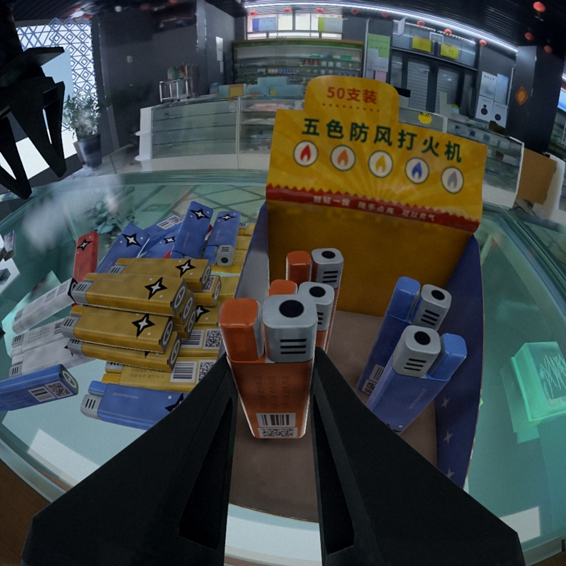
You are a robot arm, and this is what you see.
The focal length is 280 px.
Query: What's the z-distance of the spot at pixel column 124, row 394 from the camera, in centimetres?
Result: Looking through the camera, the spot at pixel column 124, row 394 is about 14.0 cm away.
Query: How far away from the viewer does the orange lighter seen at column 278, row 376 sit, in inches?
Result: The z-distance from the camera to the orange lighter seen at column 278, row 376 is 3.1 in.
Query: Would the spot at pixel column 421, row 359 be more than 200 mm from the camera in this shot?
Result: No
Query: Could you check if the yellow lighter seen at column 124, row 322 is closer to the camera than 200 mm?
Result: Yes
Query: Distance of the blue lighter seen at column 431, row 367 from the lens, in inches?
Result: Seen from the camera, the blue lighter seen at column 431, row 367 lies at a depth of 3.5 in.
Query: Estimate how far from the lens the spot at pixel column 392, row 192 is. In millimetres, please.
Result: The spot at pixel column 392, row 192 has a depth from the camera of 145 mm.
